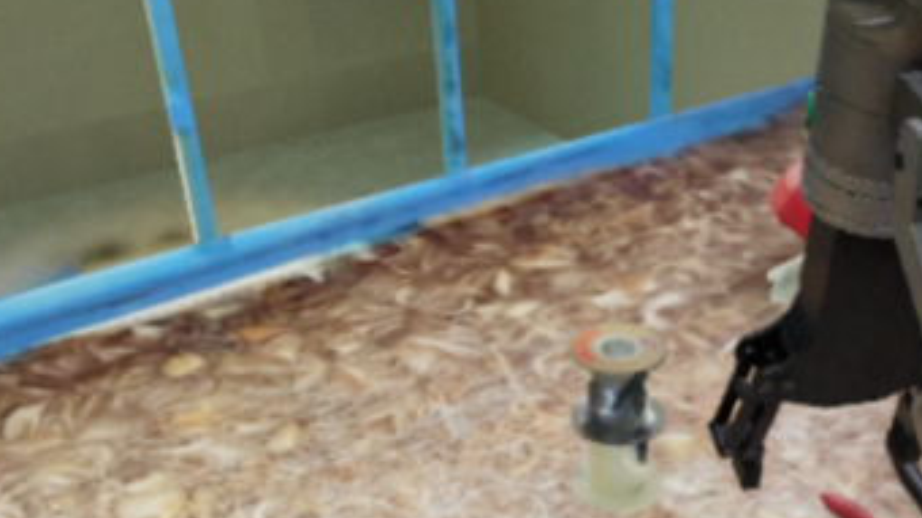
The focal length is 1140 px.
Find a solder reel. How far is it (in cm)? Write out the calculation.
Location: (606, 356)
Endpoints: (618, 323), (618, 444)
Size in pixels = 444 − 323 = 121 px
Actual size ≈ 6.6 cm
Depth = focal length × actual size ÷ size in pixels = 1140 × 6.6 ÷ 121 = 62.2 cm
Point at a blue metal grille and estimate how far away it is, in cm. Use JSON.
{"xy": [429, 207], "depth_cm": 92.3}
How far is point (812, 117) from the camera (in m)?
0.401
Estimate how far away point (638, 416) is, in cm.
60.9
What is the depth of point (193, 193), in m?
0.828
